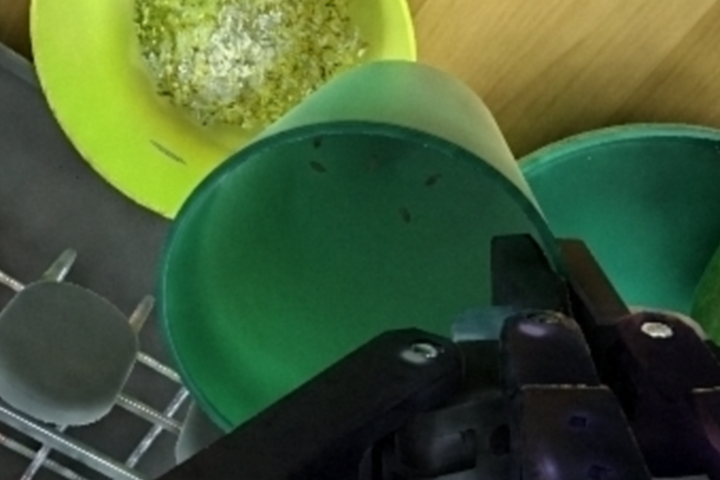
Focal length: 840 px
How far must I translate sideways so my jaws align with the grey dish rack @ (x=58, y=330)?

Left by 12.1 centimeters

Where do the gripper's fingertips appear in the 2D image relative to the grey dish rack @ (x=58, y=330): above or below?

Above

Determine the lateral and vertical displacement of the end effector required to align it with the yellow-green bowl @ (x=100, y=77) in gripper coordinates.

Left by 12.4 centimeters; up by 1.1 centimeters

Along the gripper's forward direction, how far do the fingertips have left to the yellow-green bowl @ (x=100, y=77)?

14.2 centimeters

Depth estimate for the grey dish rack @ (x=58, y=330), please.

23.8 centimeters

